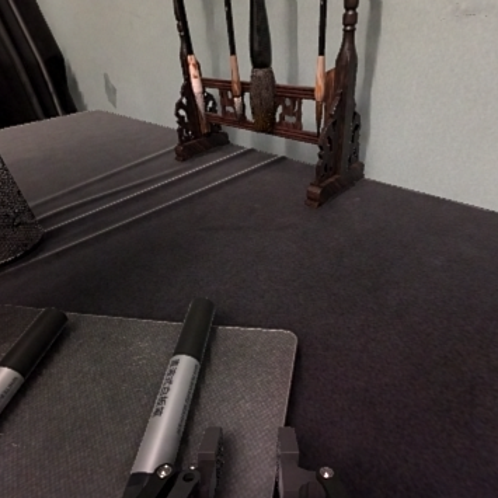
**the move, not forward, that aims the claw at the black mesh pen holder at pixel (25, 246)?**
Left: 22.7 cm; up: 8.3 cm.

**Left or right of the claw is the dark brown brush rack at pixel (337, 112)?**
Right.

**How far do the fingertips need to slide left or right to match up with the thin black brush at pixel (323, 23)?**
Right: 6.0 cm.

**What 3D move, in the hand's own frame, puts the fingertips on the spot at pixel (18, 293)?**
Left: 20.6 cm; up: 4.4 cm; forward: 13.8 cm.

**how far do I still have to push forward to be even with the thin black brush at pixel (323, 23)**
18.1 cm.

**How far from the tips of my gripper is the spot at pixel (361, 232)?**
23.1 cm.

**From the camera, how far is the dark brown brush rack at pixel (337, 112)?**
32.5 cm.

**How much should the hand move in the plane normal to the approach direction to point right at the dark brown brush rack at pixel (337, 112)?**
Right: 8.0 cm; up: 21.5 cm.

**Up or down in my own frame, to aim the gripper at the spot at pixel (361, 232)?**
Up.

